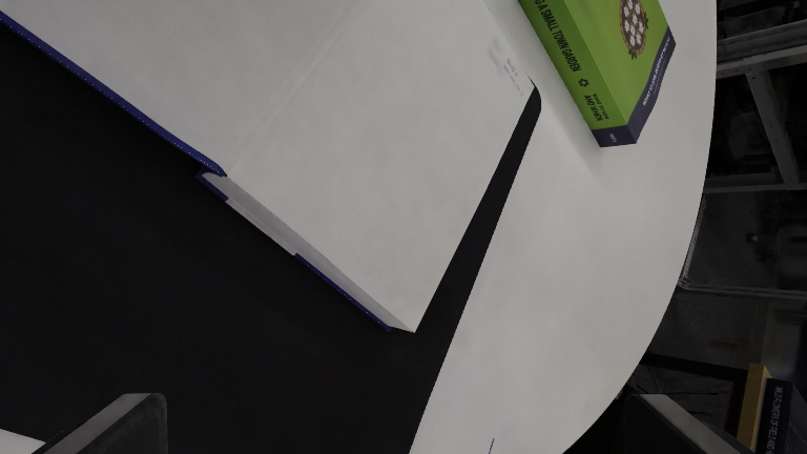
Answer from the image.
| the spot at (244,264) ahead of fingertips along the gripper's pointing direction | 213mm. |
| sideways and up-down end effector shift to the spot at (343,112) | Left by 37mm and up by 93mm. |
| fingers to the spot at (107,255) forward along the approach axis | 164mm. |
| L/R offset from the jaws to the spot at (244,264) | Left by 98mm. |
| the spot at (107,255) left or right of hand | Left. |
| vertical TCP jog to the spot at (107,255) in wrist frame | Up by 10mm. |
